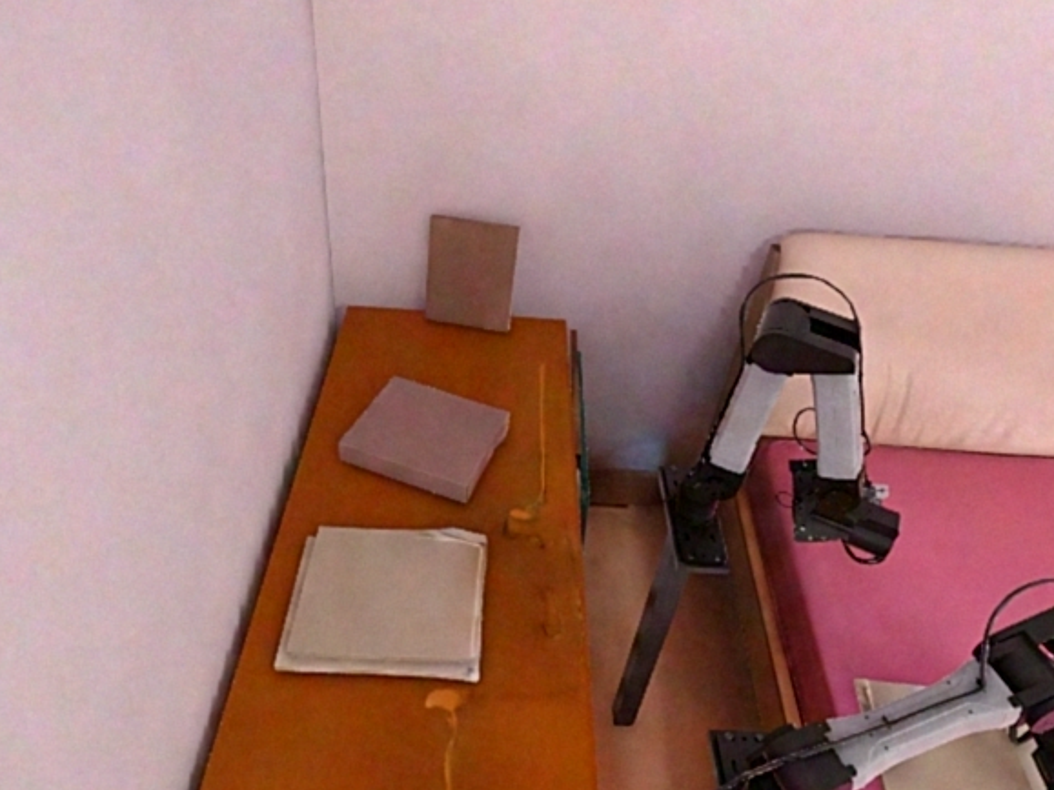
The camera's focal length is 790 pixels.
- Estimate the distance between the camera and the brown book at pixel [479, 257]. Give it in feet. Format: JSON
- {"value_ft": 5.4}
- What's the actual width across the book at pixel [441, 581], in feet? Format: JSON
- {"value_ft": 0.9}
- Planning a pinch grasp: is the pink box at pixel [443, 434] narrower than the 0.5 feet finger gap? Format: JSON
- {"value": false}
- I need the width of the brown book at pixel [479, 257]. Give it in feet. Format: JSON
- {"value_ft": 0.6}
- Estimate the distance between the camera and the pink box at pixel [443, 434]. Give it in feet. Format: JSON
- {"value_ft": 4.6}
